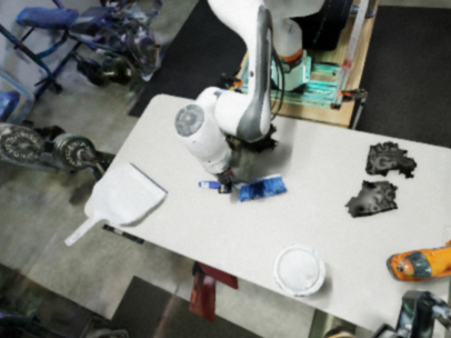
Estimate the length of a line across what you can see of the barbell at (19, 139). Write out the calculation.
True size: about 13.2 cm
Endpoints: (19, 125), (19, 163)
Size in the image = 163 - 125 = 38 px
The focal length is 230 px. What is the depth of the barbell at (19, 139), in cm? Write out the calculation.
Depth = focal length * true size / size in the image = 230 * 13.2 / 38 = 79.9 cm
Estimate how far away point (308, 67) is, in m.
1.069
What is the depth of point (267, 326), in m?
1.410
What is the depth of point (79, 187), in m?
2.035
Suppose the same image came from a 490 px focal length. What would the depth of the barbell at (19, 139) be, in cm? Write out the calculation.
Depth = focal length * true size / size in the image = 490 * 13.2 / 38 = 170.2 cm
